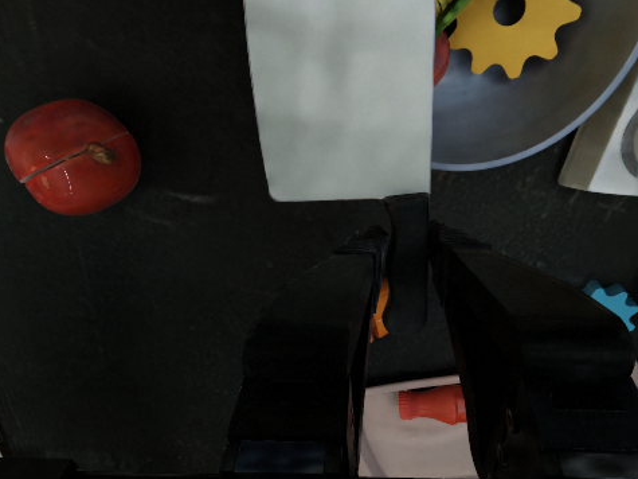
How far does the camera sit from the red cylindrical toy seen at (429,404)? No need to be exact. Answer: 11 inches
How far does the camera sit from the cleaver seen at (341,67)? No need to be exact. Answer: 5 inches
How far does the camera sit from pixel (267,113)? No need to be exact. Answer: 5 inches
How far does the camera sit from pixel (139,339)? No need to be exact. Answer: 12 inches
How far does the camera sit from pixel (102,132)? No need to be exact. Answer: 8 inches
